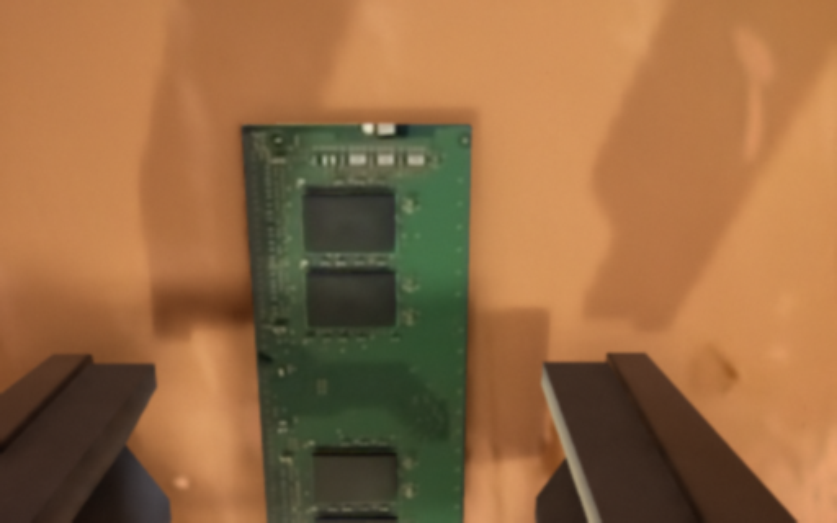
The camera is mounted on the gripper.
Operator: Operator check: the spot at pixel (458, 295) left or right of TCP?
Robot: right
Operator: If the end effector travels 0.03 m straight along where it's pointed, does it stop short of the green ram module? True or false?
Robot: False.
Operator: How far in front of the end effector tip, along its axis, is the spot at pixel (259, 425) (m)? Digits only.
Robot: 0.015
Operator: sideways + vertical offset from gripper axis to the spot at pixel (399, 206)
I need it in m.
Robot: right: 0.006, up: 0.026
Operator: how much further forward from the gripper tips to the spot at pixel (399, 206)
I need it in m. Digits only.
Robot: 0.013
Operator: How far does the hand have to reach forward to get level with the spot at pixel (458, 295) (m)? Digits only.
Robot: 0.013
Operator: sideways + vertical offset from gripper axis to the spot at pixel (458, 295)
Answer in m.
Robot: right: 0.013, up: 0.014
